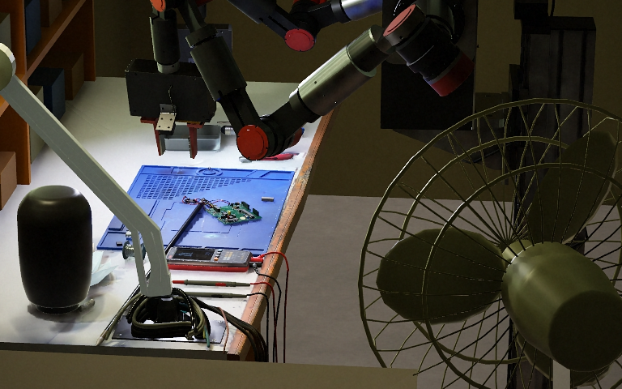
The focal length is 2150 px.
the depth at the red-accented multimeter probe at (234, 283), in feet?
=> 11.6ft
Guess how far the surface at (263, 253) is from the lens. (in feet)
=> 12.1ft
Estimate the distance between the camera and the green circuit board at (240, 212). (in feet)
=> 12.7ft
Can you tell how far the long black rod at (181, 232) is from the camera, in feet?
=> 12.3ft
